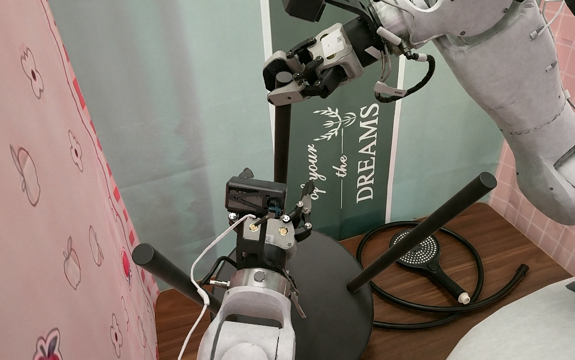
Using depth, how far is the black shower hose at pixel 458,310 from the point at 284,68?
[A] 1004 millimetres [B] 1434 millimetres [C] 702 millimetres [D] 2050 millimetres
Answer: [C]
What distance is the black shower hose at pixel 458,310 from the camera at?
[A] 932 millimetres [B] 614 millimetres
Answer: [A]
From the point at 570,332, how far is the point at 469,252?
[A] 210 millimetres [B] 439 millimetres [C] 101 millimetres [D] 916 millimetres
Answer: [D]
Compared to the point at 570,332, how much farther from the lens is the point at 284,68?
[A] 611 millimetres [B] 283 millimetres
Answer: [B]
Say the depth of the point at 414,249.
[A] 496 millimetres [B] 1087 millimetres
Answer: [B]
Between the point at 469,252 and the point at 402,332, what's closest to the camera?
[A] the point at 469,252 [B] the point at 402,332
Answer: [B]
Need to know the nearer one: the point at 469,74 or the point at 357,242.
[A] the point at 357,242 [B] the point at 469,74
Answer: [B]
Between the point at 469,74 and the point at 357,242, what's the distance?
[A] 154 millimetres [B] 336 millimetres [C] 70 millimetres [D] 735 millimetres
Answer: [D]
